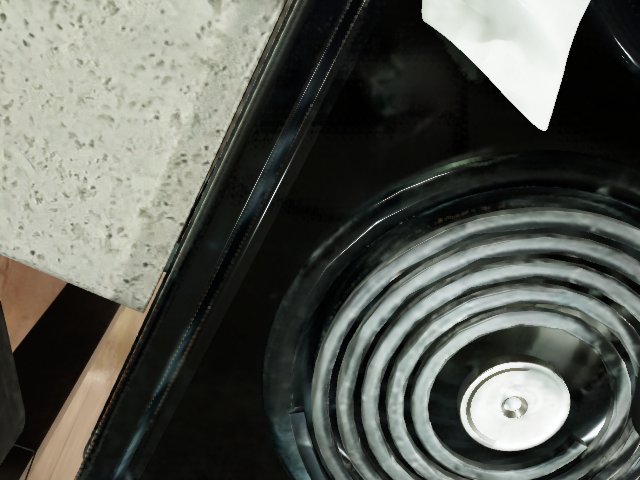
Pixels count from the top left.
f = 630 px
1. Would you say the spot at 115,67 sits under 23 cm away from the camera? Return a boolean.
False
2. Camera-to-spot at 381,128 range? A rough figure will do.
25 cm
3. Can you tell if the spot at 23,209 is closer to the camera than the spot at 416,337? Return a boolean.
False
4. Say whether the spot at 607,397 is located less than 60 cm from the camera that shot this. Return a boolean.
True
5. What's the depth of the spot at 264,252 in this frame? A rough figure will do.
27 cm
